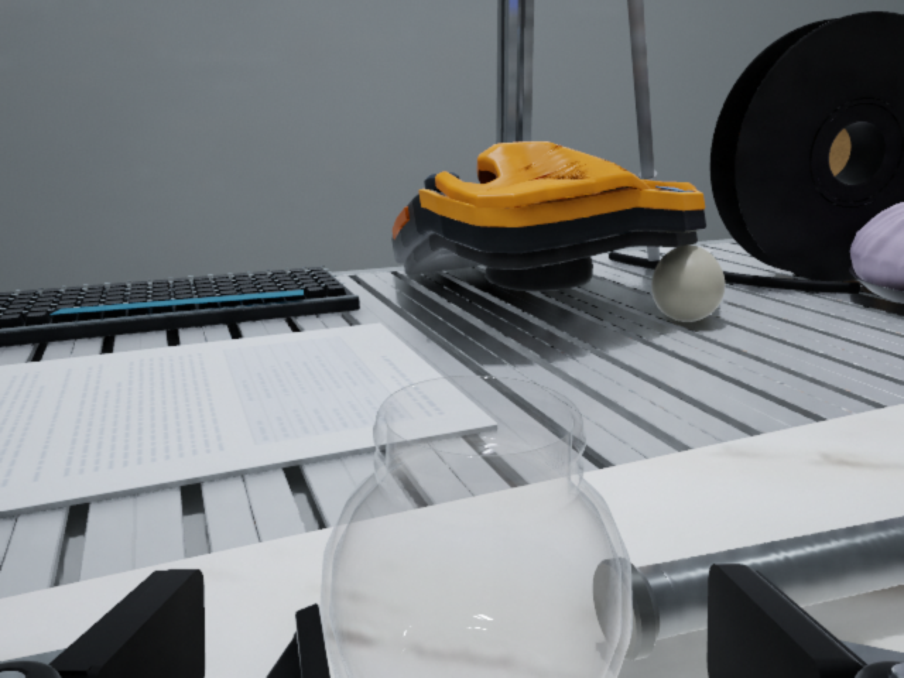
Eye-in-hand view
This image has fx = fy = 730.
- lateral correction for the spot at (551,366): right
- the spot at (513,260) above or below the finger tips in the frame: above
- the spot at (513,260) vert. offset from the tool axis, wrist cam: up 8 cm
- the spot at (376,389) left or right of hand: left
